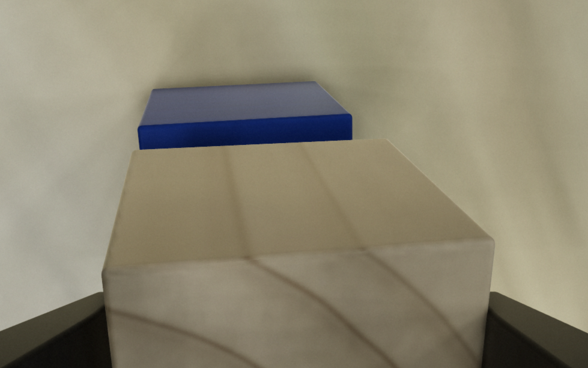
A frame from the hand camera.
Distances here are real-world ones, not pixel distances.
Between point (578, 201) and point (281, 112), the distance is 132 millimetres.
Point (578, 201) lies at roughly 233 millimetres from the camera.
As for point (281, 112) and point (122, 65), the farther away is point (122, 65).
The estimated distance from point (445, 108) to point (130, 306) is 157 millimetres.
